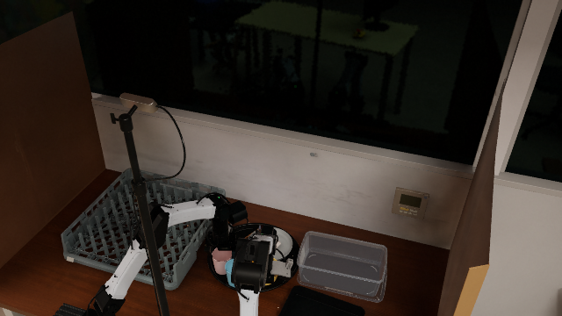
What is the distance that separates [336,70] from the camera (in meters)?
1.75

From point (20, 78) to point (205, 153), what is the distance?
756mm

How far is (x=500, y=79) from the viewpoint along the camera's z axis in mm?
1572

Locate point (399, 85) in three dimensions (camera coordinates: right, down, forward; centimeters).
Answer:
(41.4, -25.4, 170.6)

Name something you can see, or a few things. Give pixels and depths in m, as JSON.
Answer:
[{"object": "clear plastic bin", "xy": [345, 258], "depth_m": 1.907}, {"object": "clear lid", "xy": [378, 297], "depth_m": 1.759}, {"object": "grey dishwasher rack", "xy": [88, 224], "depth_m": 1.913}]

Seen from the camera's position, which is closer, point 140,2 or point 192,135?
point 140,2

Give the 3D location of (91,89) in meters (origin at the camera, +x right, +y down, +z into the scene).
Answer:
(-0.851, -0.310, 2.187)

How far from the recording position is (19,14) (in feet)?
6.84

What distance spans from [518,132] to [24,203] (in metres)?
1.85

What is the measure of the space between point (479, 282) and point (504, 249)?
1.10 m

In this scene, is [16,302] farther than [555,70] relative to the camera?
Yes

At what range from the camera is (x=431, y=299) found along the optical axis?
1760mm

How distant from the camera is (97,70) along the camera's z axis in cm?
211.6

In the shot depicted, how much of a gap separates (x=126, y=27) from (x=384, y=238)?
1.35 meters

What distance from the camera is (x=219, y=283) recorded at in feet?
5.92

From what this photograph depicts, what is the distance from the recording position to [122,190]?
2205mm

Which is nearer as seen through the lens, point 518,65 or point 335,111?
point 518,65

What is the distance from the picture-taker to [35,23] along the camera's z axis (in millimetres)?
2083
